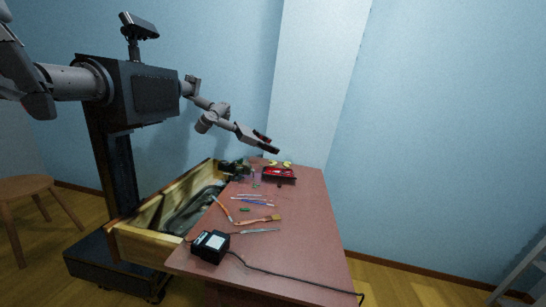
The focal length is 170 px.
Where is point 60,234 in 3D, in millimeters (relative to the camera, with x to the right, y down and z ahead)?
(-1754, 671, 1399)

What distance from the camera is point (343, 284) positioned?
487mm

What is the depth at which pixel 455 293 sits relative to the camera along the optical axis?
1432 mm

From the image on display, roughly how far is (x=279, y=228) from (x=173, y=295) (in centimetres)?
107.1

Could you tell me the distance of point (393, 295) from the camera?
4.410 feet

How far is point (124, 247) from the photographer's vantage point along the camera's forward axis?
627 mm

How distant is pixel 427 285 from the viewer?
1467mm

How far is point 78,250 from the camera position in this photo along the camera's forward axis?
92.8 cm

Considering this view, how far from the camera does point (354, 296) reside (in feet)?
1.515

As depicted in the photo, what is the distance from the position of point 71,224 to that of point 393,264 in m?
2.917

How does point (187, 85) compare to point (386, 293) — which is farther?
point (386, 293)

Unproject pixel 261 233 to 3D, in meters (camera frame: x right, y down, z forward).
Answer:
(-0.042, 0.289, 0.615)

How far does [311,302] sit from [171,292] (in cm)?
119.7

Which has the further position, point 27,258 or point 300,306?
point 27,258

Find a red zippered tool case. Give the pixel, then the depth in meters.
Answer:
[266,170], 1.076 meters

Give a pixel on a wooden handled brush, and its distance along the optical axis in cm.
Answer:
[262, 219], 66.6 cm

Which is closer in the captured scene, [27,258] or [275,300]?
[275,300]

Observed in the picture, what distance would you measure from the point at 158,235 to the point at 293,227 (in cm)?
48.1

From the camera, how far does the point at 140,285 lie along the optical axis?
883mm

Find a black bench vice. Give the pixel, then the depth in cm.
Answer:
(221, 165), 91.1 cm
